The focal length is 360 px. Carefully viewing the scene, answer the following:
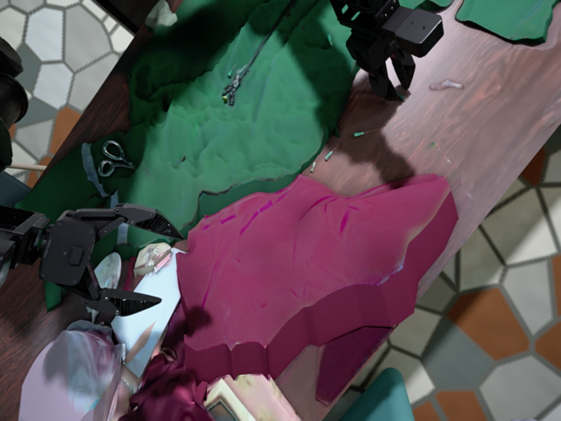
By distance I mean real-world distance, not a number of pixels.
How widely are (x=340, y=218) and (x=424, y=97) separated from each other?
293 millimetres

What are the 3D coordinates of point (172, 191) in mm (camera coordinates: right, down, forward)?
(-233, -41, 767)

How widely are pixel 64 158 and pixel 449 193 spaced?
34.32 inches

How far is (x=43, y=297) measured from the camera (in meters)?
0.871

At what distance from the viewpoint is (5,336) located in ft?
2.920

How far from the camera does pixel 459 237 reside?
2.209 feet

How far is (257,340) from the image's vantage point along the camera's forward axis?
2.281 feet

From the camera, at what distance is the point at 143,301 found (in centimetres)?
49.6

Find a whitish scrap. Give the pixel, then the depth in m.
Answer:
(446, 83), 0.687 m

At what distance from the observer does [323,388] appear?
712 mm

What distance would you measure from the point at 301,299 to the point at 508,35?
0.627 meters

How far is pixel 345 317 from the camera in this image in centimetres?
69.1

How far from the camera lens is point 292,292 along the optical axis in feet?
2.257

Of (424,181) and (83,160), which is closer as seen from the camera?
(424,181)

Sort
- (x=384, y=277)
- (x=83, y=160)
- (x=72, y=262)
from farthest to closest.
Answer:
(x=83, y=160)
(x=384, y=277)
(x=72, y=262)

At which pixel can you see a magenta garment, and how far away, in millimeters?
(317, 280), 673 millimeters

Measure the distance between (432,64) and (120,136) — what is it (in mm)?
692

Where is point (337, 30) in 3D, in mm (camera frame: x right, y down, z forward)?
(116, -367, 728)

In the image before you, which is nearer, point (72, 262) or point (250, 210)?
point (72, 262)

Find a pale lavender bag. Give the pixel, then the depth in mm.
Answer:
(75, 385), 700 mm
